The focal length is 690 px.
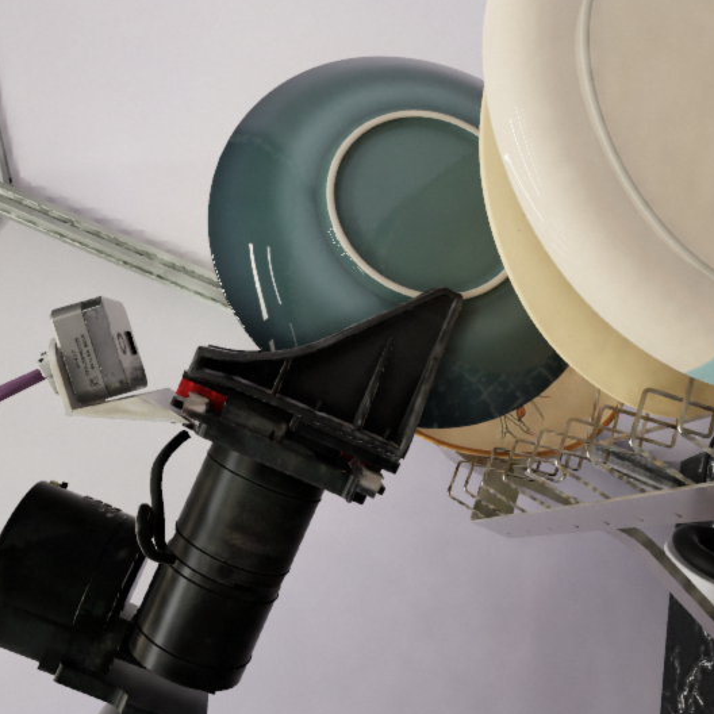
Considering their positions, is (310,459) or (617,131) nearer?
(617,131)

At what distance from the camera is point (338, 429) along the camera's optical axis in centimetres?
29.0

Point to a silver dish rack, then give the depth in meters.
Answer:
[670,503], 0.294 meters

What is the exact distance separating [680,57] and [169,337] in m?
0.686

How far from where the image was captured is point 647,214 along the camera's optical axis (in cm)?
22.4

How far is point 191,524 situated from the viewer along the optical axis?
298 millimetres

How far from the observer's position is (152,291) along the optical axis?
85.6 centimetres

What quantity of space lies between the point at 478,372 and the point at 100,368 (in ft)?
0.557

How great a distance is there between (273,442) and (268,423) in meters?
0.012

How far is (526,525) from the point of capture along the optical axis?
0.423m

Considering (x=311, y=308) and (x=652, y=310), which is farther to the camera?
(x=311, y=308)

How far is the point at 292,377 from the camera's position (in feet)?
1.009

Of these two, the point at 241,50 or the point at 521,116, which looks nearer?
the point at 521,116

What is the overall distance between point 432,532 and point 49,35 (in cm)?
65.7

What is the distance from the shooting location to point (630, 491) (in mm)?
933

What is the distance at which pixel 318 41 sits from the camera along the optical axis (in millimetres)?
567

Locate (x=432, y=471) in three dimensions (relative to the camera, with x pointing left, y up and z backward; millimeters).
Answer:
(-94, -143, -861)

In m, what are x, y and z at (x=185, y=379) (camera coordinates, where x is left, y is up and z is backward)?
(0.072, -0.009, -0.288)
